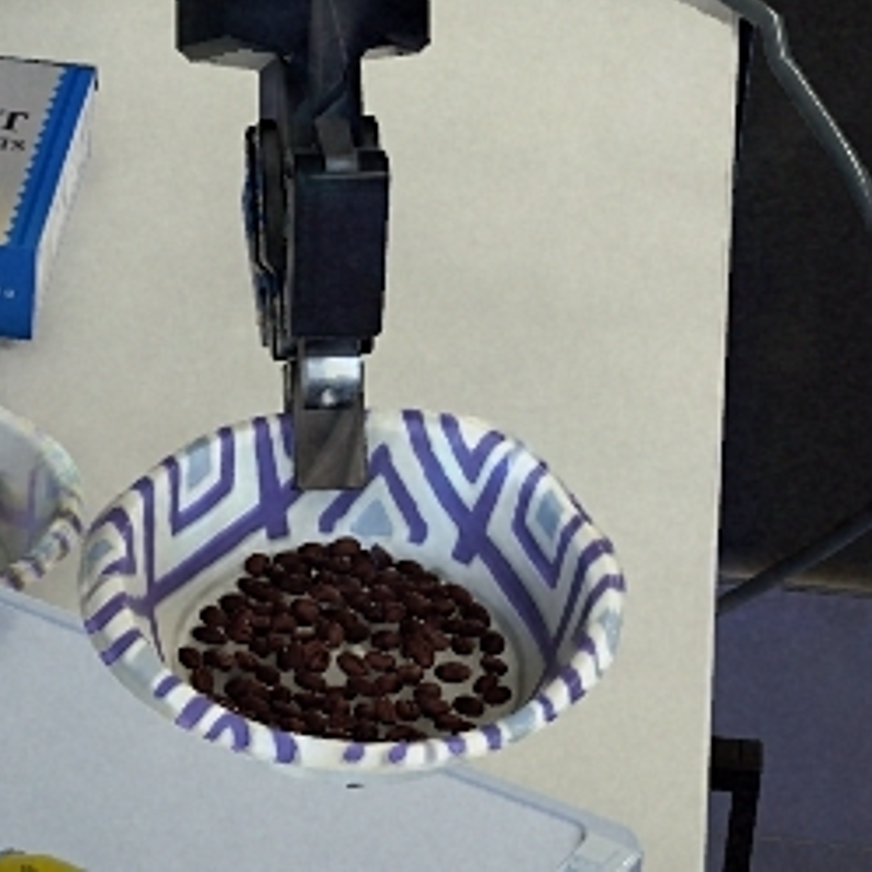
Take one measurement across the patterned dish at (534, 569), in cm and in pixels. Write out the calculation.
Actual size ≈ 15.3 cm
Opposite edges: (77, 597), (625, 597)
Apparent size = 625 - 77 = 548 px
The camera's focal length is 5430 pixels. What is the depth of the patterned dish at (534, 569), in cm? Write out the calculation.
Depth = focal length × actual size / apparent size = 5430 × 15.3 / 548 = 151.6 cm
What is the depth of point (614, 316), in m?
2.11
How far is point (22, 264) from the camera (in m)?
2.05
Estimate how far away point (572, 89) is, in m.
2.27
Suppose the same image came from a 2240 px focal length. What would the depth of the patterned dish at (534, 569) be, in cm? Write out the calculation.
Depth = focal length × actual size / apparent size = 2240 × 15.3 / 548 = 62.5 cm
